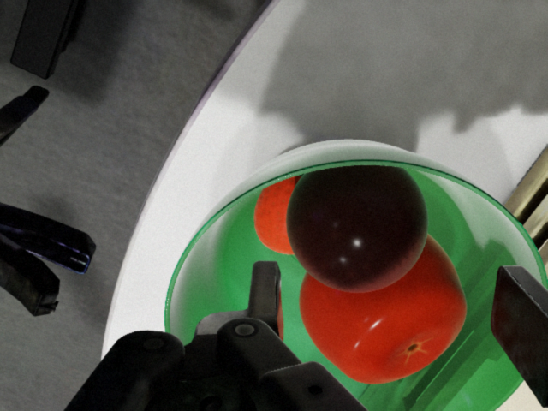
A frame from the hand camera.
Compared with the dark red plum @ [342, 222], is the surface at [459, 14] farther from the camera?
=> Yes.
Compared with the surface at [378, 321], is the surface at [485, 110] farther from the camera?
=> Yes.
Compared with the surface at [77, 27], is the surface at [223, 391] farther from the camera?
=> No.
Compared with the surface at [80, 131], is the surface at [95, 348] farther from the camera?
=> Yes.
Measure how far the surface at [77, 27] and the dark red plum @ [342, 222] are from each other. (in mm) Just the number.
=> 903
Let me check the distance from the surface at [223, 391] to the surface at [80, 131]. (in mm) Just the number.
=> 1021
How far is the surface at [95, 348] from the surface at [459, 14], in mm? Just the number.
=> 1255
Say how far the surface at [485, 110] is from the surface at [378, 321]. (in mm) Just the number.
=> 116
